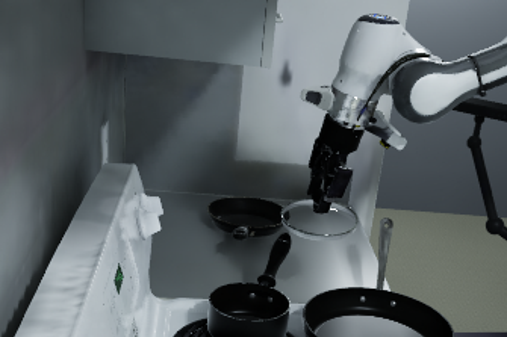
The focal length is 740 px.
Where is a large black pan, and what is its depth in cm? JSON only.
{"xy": [357, 331], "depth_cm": 137.1}
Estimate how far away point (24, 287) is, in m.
0.901
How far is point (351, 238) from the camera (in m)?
1.827
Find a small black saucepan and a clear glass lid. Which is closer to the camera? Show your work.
Small black saucepan: pixel (256, 324), depth: about 124.3 cm
Clear glass lid: pixel (306, 215), depth: about 138.2 cm
Comparison: 124.3 < 138.2
Answer: small black saucepan
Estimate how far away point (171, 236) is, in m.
1.713
